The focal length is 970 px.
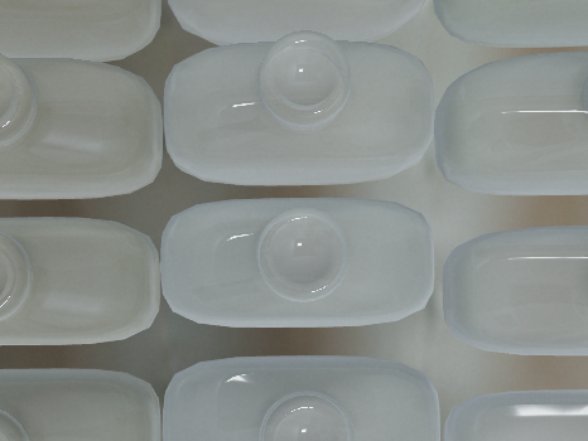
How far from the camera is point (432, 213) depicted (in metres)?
0.164

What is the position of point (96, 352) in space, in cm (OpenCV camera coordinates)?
(-3.3, 2.2, 15.9)

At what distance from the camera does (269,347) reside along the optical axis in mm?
161

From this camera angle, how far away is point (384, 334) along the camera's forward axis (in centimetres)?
16.2

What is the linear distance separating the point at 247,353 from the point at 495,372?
41mm

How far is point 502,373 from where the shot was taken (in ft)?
0.531

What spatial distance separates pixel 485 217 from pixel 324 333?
0.033m

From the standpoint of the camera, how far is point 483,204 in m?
0.165

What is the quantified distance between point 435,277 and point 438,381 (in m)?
0.017

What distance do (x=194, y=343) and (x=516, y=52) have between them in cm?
7.3

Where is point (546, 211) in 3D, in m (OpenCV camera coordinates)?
(0.042, -0.002, 0.165)

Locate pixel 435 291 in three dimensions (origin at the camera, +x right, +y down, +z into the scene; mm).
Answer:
(24, 12, 163)

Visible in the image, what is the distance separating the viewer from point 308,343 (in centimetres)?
16.1

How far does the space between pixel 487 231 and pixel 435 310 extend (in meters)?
0.016

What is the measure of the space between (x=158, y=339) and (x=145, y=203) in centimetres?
2.3

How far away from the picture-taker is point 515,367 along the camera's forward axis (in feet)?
0.532

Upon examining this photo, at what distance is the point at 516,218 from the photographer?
0.165m

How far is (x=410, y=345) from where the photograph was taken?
0.162 m
